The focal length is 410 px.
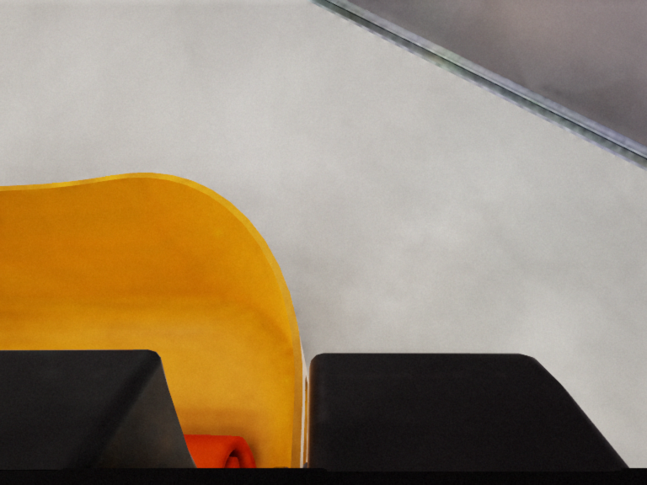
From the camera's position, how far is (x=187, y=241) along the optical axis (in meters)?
0.175

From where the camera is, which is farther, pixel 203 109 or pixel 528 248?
pixel 203 109

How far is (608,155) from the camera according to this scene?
11.96 inches

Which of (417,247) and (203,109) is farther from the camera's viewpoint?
(203,109)

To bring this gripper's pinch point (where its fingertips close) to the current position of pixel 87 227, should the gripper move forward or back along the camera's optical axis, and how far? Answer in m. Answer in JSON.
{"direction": "forward", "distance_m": 0.045}

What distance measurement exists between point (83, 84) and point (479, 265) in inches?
13.93

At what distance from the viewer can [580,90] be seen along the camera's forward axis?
367 millimetres

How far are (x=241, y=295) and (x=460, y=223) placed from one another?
164mm

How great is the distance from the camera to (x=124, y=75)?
35.1 cm

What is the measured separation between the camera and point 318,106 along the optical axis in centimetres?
33.1

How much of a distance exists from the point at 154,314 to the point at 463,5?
14.63 inches

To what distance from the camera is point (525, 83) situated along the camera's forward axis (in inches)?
15.58

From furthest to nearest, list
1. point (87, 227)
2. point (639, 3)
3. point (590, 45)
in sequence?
1. point (590, 45)
2. point (639, 3)
3. point (87, 227)

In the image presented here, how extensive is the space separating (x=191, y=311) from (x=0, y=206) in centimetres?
10.5

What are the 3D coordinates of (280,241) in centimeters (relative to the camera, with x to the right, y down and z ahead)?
(-3.0, -0.1, 28.6)

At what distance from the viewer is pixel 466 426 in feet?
0.091

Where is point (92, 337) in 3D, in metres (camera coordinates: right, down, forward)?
(-0.139, 0.057, 0.244)

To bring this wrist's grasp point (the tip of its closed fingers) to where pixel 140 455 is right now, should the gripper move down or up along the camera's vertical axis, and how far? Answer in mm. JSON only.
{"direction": "up", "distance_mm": 51}

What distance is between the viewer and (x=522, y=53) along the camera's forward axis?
14.71 inches

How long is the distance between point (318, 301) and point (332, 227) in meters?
0.055

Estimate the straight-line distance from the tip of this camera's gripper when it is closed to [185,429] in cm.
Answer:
11.6

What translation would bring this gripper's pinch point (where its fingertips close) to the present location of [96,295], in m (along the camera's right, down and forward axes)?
(-0.120, -0.038, 0.103)

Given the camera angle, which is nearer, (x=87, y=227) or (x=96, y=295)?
(x=87, y=227)

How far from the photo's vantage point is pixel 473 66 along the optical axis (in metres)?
0.358

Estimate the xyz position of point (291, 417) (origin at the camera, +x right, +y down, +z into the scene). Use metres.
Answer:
(-0.017, 0.089, 0.208)

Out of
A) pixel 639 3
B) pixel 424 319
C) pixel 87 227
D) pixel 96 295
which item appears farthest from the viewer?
pixel 639 3

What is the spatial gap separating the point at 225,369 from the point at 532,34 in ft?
1.212
